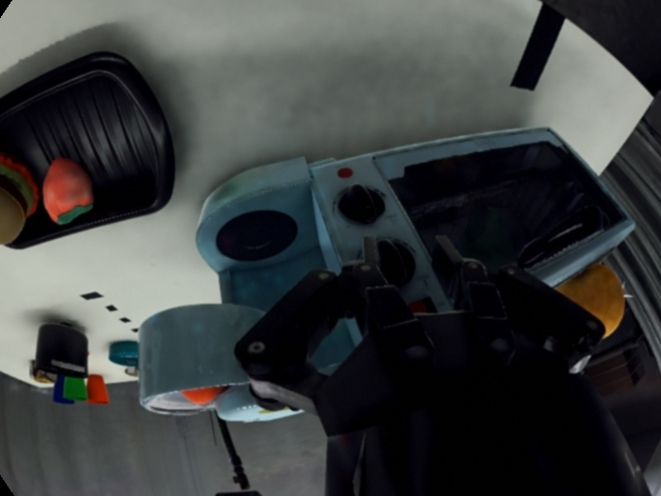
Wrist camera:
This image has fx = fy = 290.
Operator: Which direction, up or down in its own view, must the hand go to point right at the point at (159, 197)?
Robot: Up
Operator: What translation, sideways and vertical only, points the jaws at the point at (219, 176) in meters?
Robot: Left by 0.159 meters, up by 0.030 meters
Operator: Is the point at (318, 173) less than 0.28 meters from the gripper's fingertips? (Y/N)
Robot: Y
